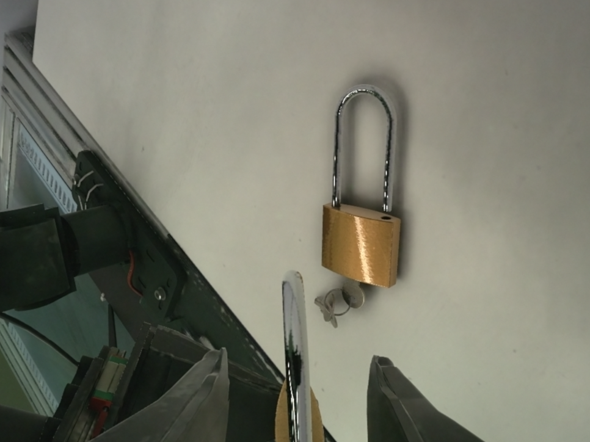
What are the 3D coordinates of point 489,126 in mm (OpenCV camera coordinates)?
(104, -51, 299)

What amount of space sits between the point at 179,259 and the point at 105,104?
0.584 ft

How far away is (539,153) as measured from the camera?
0.284 meters

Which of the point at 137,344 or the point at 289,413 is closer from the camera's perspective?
the point at 289,413

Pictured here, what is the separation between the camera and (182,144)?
1.621ft

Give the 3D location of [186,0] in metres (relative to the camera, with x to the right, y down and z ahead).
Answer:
(-0.086, -0.175, 0.447)

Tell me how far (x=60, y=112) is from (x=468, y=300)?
52.9 centimetres

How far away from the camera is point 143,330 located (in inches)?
9.59

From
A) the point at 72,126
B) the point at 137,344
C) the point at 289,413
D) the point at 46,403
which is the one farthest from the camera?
the point at 46,403

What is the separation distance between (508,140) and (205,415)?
9.38 inches

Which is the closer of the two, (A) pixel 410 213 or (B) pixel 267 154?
(A) pixel 410 213

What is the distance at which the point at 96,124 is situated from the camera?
23.34 inches

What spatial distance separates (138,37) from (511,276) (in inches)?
14.94

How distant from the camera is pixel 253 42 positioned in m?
0.407

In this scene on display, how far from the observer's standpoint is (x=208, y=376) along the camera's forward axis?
116 mm

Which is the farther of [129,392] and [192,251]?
[192,251]

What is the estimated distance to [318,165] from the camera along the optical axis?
0.389 meters

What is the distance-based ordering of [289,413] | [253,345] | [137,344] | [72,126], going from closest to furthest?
[289,413]
[137,344]
[253,345]
[72,126]

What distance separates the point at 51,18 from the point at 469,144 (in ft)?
1.640

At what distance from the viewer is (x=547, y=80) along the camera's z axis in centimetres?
27.4

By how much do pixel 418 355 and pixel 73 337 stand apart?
556 millimetres

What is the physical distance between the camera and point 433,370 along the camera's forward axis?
0.361 m

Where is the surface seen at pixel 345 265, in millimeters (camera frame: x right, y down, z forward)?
(33, 29, 368)
